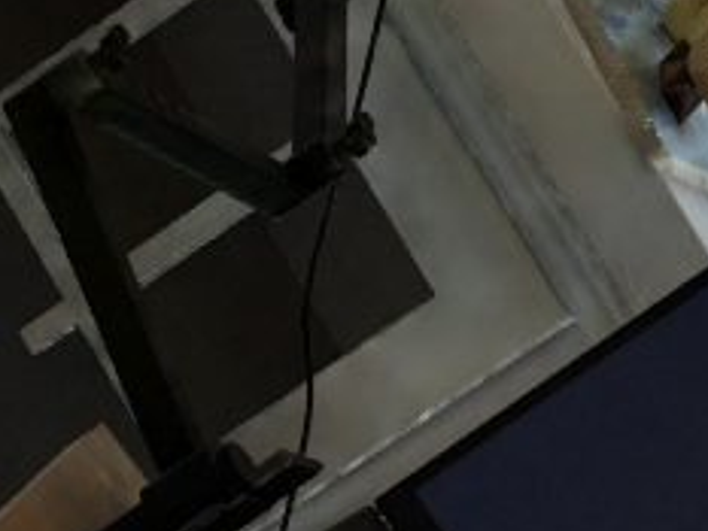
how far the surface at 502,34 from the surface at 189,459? The Euclidean distance from the surface at 502,34 to the surface at 189,459 measures 0.8 metres.
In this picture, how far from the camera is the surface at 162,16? Seen from the camera, the surface at 162,16 lies at a depth of 4.4 metres.
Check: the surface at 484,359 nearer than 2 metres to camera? No
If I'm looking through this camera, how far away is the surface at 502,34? The picture puts the surface at 502,34 at a depth of 4.3 metres.
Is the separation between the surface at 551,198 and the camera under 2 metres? No
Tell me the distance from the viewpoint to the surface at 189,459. The picture puts the surface at 189,459 at a depth of 3.5 metres.
